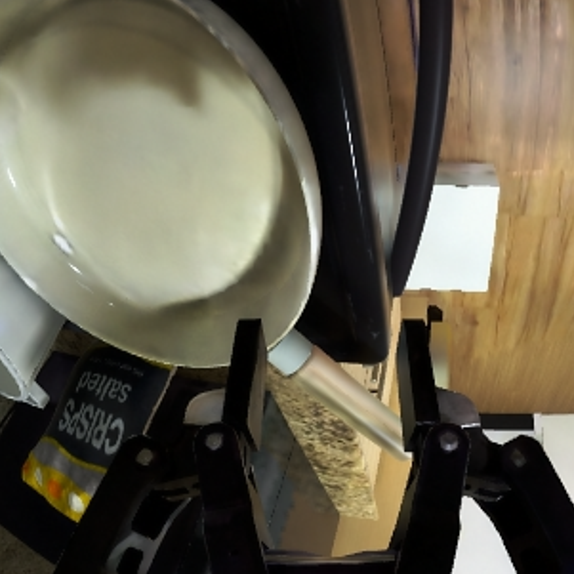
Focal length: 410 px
From the lens, the pan at 69,124 is about twenty-two centimetres away.
The remaining forward travel before the fingers are even with the spot at pixel 138,327 is twelve centimetres.
In this image, the depth of the spot at pixel 330,256 is roughly twenty-eight centimetres.
The left-right offset of the pan at 69,124 with respect to the end effector is eighteen centimetres left.
The horizontal offset in the image from the tool tip to the spot at pixel 138,327 is seventeen centimetres left.
